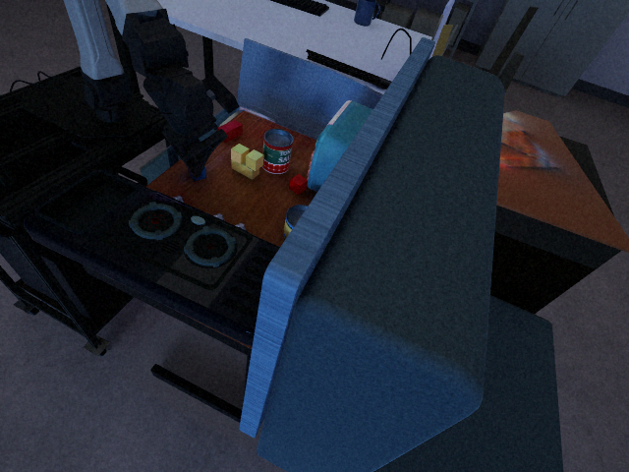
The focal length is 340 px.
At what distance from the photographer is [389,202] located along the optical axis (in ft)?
1.196

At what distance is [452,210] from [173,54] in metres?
0.491

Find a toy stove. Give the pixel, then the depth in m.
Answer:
[147,249], 0.578 m

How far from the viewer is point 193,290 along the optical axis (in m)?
0.541

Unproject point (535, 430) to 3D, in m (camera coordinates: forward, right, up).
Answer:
(0.808, 0.518, -0.456)

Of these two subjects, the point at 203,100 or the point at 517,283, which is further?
the point at 517,283

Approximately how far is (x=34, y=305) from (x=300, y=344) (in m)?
1.118

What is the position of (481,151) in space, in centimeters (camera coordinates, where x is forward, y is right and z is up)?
(46.7, 22.6, 11.4)

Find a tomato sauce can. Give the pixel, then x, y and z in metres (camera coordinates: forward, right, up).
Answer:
[280,160], at (0.795, -0.078, 0.174)

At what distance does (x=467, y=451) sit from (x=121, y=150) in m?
1.023

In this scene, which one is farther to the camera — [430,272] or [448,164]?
[448,164]

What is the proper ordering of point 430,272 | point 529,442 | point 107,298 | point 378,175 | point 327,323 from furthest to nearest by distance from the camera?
point 107,298, point 529,442, point 378,175, point 430,272, point 327,323

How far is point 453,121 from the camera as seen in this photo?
0.510 metres

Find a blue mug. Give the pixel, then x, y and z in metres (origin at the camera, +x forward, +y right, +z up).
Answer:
[363, 12], at (1.496, 0.212, 0.972)

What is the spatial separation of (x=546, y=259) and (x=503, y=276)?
138 mm

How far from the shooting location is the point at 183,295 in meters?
0.533

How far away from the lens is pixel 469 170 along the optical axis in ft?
1.414

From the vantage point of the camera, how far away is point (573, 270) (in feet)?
3.272

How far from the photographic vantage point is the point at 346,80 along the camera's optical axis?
0.988m

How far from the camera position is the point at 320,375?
342mm
